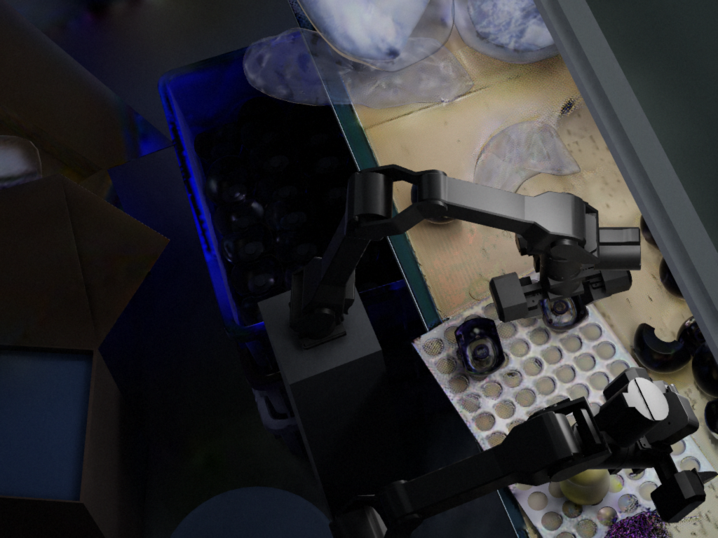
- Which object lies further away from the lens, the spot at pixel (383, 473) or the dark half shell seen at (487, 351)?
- The spot at pixel (383, 473)
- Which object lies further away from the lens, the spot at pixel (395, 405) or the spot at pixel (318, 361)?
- The spot at pixel (395, 405)
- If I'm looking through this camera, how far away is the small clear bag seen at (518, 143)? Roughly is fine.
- 10 feet
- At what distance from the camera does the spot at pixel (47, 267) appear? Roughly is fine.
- 11 feet
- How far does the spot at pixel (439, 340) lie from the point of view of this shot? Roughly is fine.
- 9 feet
